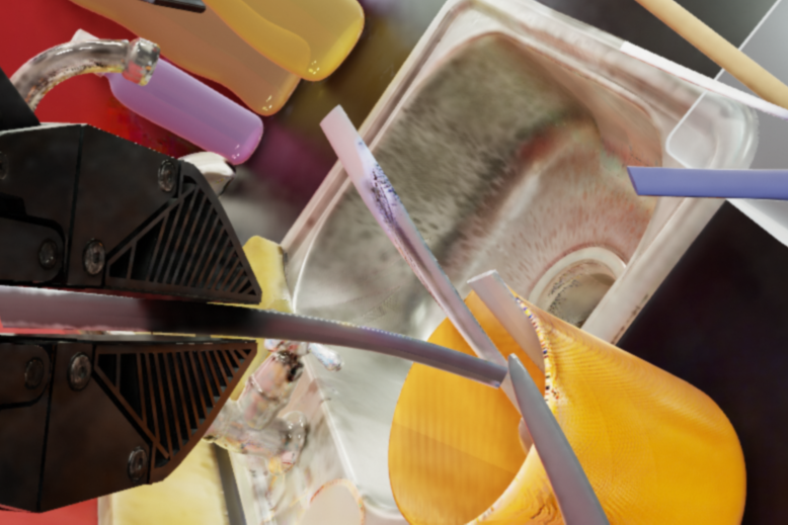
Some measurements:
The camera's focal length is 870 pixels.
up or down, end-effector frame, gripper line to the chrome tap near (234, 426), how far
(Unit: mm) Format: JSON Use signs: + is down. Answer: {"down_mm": 58}
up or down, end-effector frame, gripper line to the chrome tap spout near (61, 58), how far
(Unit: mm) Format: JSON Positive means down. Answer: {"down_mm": -133}
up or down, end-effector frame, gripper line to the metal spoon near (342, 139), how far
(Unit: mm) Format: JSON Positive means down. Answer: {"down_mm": -64}
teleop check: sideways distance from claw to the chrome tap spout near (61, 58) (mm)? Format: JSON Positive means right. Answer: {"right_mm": -174}
